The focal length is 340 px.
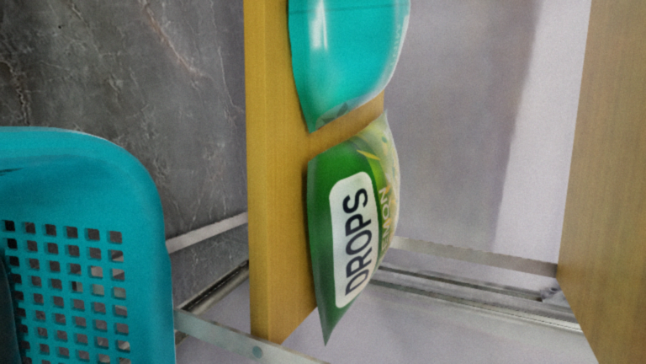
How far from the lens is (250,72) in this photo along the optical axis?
158 millimetres

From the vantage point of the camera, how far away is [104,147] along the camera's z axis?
0.148 m

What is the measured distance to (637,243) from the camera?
0.509 feet

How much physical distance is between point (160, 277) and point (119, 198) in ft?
0.153

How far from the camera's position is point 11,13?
20.1cm

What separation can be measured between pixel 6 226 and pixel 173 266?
0.464ft

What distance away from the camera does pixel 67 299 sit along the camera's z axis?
189 millimetres

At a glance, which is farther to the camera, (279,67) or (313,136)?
(313,136)

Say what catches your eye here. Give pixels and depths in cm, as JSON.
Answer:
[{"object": "green snack bag", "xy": [348, 190], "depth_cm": 20.4}, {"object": "teal vegetable basket", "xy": [66, 179], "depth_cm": 16.3}]

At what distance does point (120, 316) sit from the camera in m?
0.184

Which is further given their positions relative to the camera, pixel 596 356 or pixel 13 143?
pixel 596 356

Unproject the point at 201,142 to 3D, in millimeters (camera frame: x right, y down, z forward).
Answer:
(-124, -40, 346)

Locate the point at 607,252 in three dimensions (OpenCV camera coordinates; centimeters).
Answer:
(15.7, 3.9, 18.7)

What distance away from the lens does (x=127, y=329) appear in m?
0.289

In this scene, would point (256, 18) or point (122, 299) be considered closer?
point (256, 18)

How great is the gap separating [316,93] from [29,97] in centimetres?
18.3

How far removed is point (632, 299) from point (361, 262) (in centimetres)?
13.7

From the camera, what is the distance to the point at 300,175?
19.2cm
